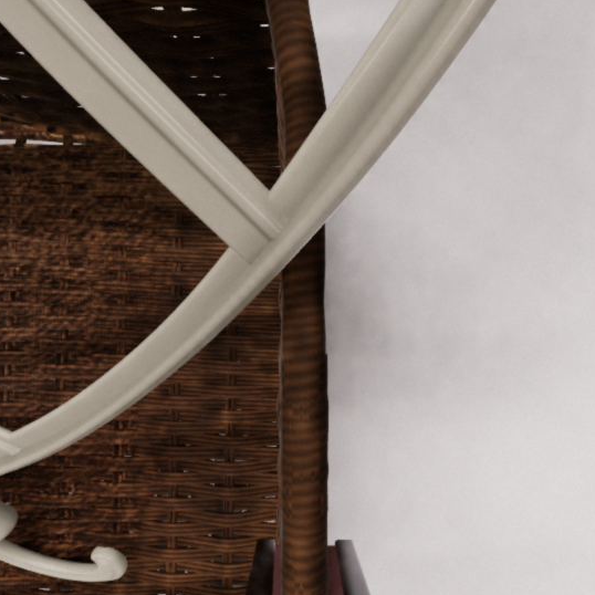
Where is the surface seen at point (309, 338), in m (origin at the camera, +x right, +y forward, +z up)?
(0.002, 0.071, -0.007)

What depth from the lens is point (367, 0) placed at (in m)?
0.23

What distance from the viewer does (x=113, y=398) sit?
0.289ft

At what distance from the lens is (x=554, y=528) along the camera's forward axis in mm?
244

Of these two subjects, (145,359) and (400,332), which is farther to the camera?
(400,332)

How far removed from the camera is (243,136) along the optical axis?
0.18 metres

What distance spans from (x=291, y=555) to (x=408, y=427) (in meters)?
0.18

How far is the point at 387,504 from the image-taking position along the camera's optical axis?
0.793 ft

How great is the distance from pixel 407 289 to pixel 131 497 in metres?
0.18

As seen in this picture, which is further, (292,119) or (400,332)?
(400,332)

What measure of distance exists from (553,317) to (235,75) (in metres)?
0.22

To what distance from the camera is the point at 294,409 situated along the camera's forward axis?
72mm

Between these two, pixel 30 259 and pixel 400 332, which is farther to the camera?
pixel 400 332

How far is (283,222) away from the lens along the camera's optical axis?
5.9 cm

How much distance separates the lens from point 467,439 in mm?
242

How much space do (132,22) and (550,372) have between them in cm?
26.2

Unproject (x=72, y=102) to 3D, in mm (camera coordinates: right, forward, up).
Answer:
(-85, 149, 74)

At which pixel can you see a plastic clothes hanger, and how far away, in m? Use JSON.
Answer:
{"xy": [113, 81], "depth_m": 0.051}
